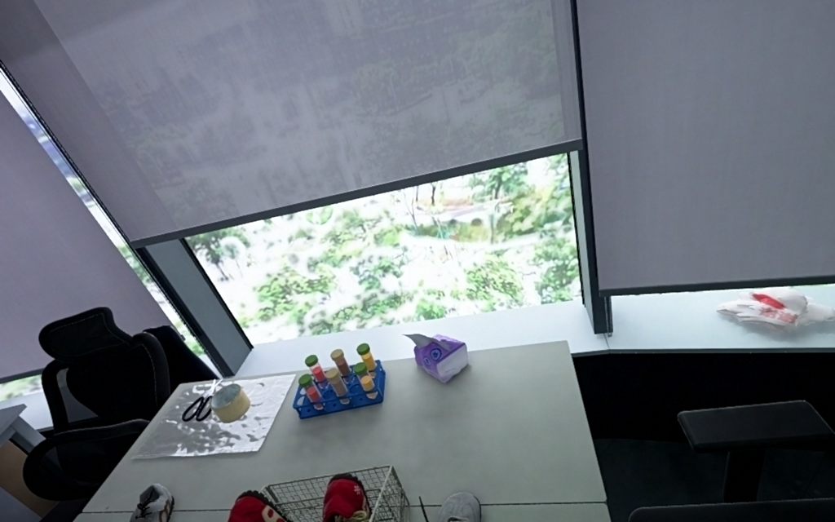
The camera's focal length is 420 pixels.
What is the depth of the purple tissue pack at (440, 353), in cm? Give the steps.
True size ≈ 15.9 cm
Opposite edges: (411, 334), (462, 368)
Size in pixels = sqrt((462 - 411)^2 + (368 - 334)^2) = 61 px
Depth = focal length * true size / size in pixels = 420 * 15.9 / 61 = 109.5 cm
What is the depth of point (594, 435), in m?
1.61
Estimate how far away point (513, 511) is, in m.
0.74
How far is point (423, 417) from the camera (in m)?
0.97
